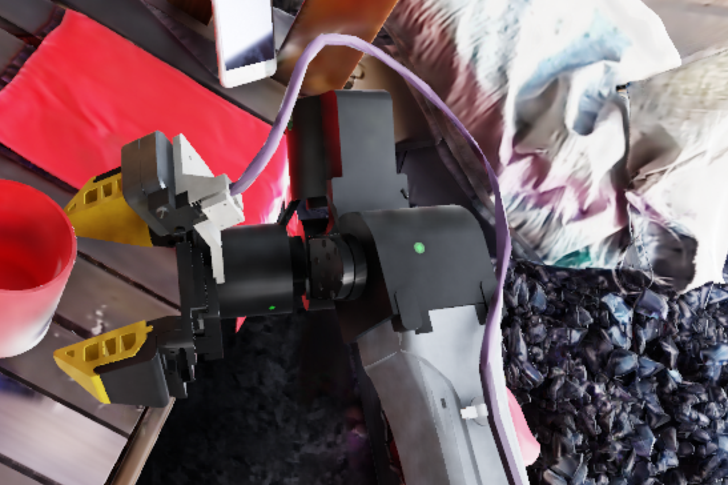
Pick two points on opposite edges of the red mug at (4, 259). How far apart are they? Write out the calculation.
True size ≈ 11.3 cm
Edge pixels: (4, 180), (4, 356)
Apparent size = 356 - 180 = 176 px
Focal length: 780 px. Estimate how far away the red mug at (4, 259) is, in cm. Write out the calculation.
Distance = focal length * true size / apparent size = 780 * 11.3 / 176 = 50.1 cm
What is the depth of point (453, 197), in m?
1.16
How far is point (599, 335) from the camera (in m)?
1.00
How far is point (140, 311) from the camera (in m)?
0.57
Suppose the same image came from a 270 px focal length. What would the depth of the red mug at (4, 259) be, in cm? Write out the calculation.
Distance = focal length * true size / apparent size = 270 * 11.3 / 176 = 17.3 cm
